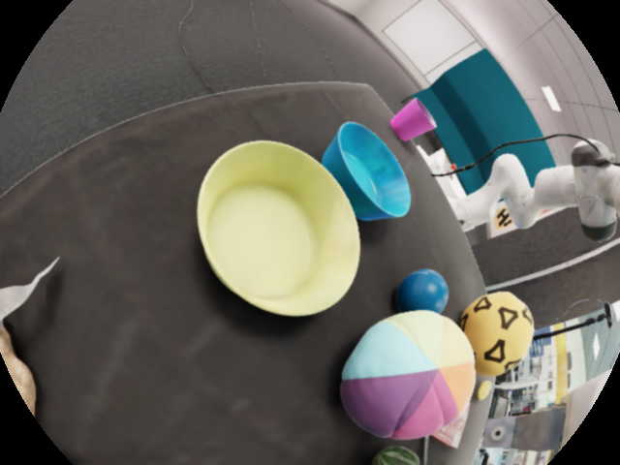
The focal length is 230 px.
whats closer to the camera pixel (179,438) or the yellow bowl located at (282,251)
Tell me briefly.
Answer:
Pixel (179,438) is nearer the lens.
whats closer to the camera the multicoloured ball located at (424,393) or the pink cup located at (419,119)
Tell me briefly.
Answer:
The multicoloured ball is nearer the lens.
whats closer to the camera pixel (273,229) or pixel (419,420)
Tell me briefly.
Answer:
Pixel (419,420) is nearer the lens.
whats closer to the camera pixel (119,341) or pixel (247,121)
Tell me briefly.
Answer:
Pixel (119,341) is nearer the lens.
